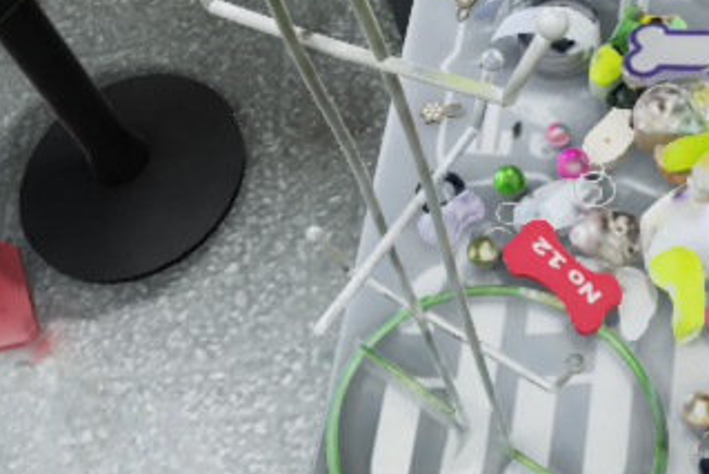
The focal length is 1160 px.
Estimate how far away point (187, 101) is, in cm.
112.9
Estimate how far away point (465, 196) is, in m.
0.548
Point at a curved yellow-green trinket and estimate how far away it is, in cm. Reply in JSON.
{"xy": [667, 268], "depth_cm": 49.6}
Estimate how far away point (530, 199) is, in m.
0.541
